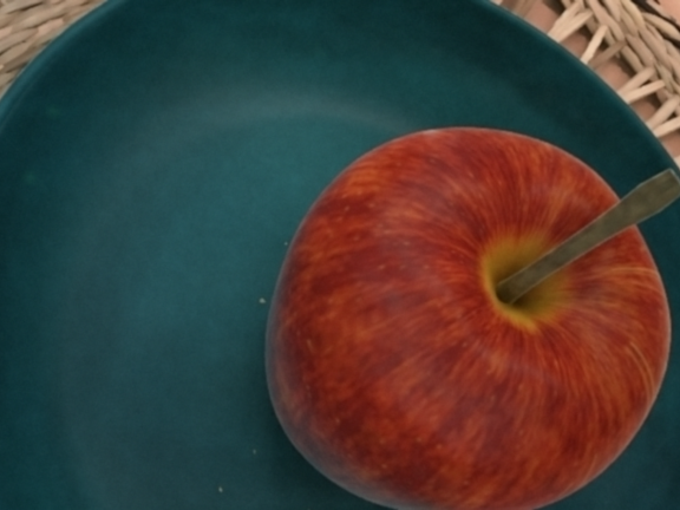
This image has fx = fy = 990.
(1) If I'm looking through this camera, how far away is the red apple at pixel [463, 363]?
A: 16.3 cm
B: 11.3 cm
Solution: A
(2) Using depth, how far is the spot at pixel [24, 383] from the red apple at pixel [463, 363]?
A: 32.5 cm
B: 58.9 cm
C: 18.0 cm
D: 9.9 cm
Solution: D
(3) Please determine whether the spot at pixel [387, 145] is closer to the camera than the spot at pixel [156, 76].
A: No
B: Yes
Solution: B
(4) Taking depth into account, what's the distance between the spot at pixel [511, 484] and the spot at pixel [634, 99]?
A: 19.2 cm
B: 12.1 cm
Solution: A
(5) In this picture, how far from the camera is the spot at pixel [24, 383]?
A: 20.9 cm
B: 40.1 cm
Solution: A
(6) The spot at pixel [597, 425] is how far from the camera?
A: 17.0 cm
B: 35.3 cm
Solution: A
